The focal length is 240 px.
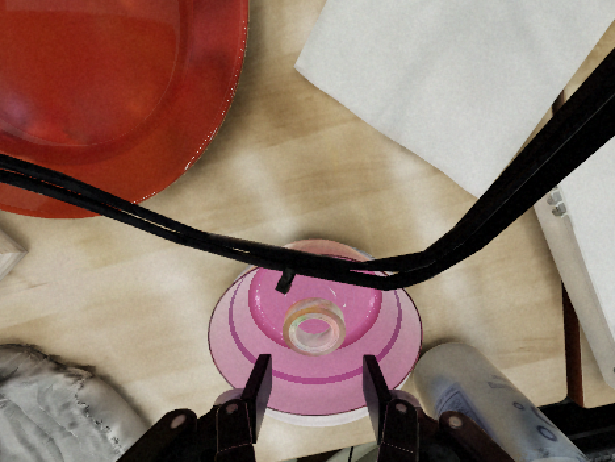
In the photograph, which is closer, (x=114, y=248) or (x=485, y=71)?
(x=485, y=71)

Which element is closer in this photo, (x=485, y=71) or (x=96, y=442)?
(x=485, y=71)

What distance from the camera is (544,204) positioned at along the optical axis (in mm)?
165

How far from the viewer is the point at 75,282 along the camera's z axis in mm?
202

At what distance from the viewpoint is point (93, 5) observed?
0.529 feet

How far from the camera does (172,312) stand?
205 mm

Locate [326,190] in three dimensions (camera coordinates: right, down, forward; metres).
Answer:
(0.015, -0.031, 0.181)

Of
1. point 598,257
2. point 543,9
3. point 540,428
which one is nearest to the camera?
point 540,428

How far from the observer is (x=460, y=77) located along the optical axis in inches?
6.36

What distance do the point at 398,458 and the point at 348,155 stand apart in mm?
164

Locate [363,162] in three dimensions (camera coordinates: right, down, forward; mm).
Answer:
(42, -50, 177)

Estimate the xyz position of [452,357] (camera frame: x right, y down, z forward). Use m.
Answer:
(0.113, 0.098, 0.178)

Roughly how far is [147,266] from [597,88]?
0.24 m

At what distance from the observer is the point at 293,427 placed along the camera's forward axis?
0.22 m

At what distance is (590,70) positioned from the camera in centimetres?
16.0

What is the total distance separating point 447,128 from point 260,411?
0.21 metres

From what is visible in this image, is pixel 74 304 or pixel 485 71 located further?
pixel 74 304

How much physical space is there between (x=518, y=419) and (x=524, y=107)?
0.20 m

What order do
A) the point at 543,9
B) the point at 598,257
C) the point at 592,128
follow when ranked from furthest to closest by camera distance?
the point at 598,257 > the point at 543,9 > the point at 592,128

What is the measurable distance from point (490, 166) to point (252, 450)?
0.21 meters

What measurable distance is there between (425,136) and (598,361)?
0.25 meters

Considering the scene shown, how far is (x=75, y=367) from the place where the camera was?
0.22 meters

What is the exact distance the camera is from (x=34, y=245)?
19.8 cm
